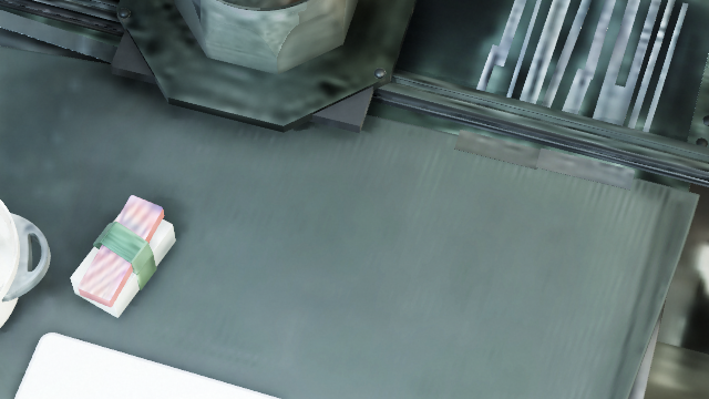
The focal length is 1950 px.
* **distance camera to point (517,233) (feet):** 4.4
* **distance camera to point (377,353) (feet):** 4.2
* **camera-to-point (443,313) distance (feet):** 4.3
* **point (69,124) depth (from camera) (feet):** 4.5
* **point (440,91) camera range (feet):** 4.5
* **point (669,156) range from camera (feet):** 4.4
